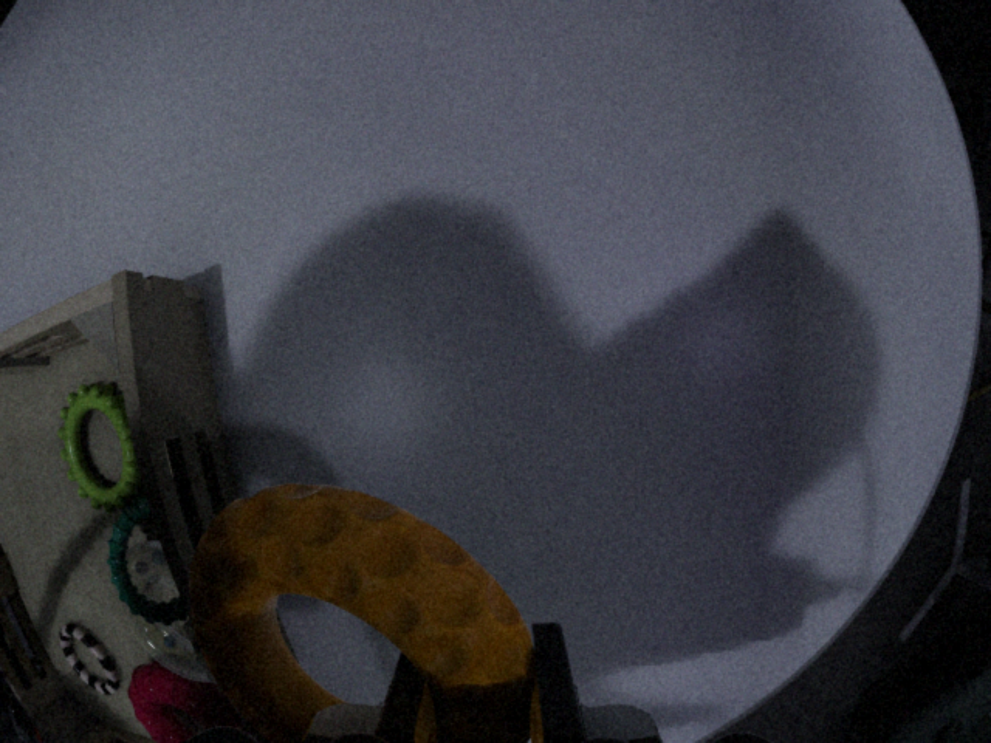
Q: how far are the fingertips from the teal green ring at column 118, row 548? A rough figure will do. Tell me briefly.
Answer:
My estimate: 0.19 m.
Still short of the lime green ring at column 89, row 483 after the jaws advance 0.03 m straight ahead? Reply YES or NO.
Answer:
YES
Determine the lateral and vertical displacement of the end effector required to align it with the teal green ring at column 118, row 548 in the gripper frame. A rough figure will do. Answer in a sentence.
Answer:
The gripper should go 0.18 m left and 0.02 m down.
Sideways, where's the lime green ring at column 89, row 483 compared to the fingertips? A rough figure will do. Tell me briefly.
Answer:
Approximately 0.21 m left.
